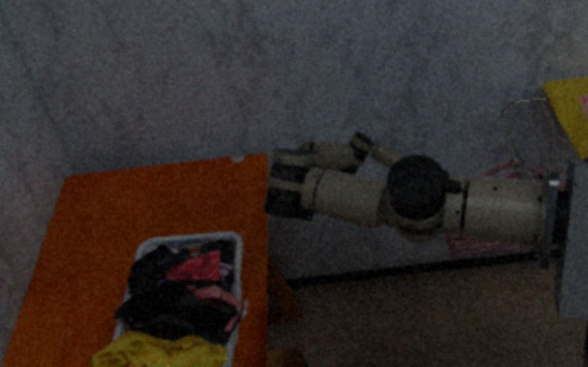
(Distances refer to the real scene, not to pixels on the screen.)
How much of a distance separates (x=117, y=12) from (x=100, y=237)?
0.60 m

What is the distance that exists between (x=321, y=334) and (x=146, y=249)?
38.78 inches

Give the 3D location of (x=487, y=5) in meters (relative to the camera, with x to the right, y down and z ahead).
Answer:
(0.525, -0.481, 1.773)

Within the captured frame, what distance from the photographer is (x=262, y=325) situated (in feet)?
5.30

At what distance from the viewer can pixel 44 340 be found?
1677 mm

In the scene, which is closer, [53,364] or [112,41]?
[53,364]

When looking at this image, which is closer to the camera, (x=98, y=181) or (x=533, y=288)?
(x=98, y=181)

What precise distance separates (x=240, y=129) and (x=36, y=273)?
0.67 meters

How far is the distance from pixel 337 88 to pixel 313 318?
0.93 metres

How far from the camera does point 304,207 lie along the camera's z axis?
144.8 cm

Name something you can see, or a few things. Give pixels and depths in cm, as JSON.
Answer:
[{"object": "yellow garment", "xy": [203, 357], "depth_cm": 135.6}, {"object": "wooden stool", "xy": [288, 361], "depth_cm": 189.2}, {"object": "black garment", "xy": [163, 315], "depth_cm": 143.6}]

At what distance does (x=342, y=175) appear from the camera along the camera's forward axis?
1.41 metres

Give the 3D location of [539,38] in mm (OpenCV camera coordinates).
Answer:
(697, -411, 1844)

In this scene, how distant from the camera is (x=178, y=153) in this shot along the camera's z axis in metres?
2.13

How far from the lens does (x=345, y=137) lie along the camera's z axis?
6.886ft

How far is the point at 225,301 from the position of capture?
1.49 m

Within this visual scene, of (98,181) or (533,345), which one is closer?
(98,181)

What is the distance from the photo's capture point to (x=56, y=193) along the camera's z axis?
202.0cm
